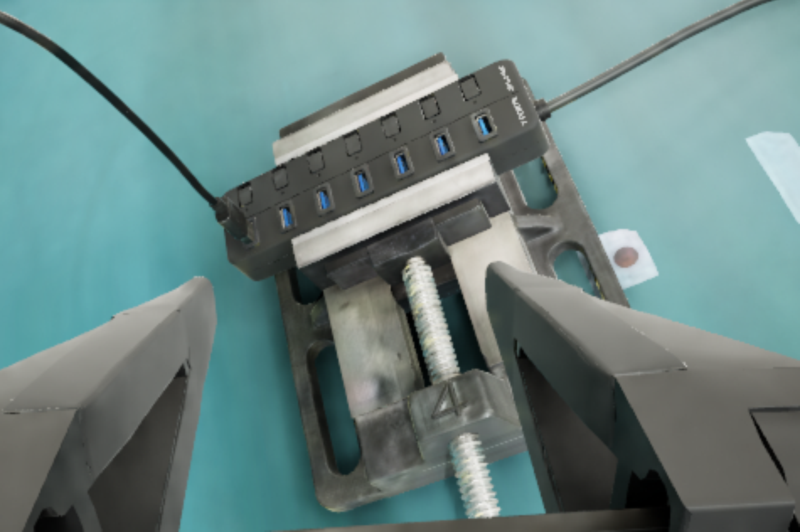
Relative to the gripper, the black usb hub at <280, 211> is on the left.
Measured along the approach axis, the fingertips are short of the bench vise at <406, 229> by 7 inches.
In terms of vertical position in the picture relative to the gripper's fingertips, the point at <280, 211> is further up.
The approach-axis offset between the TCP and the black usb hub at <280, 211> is 8 inches.
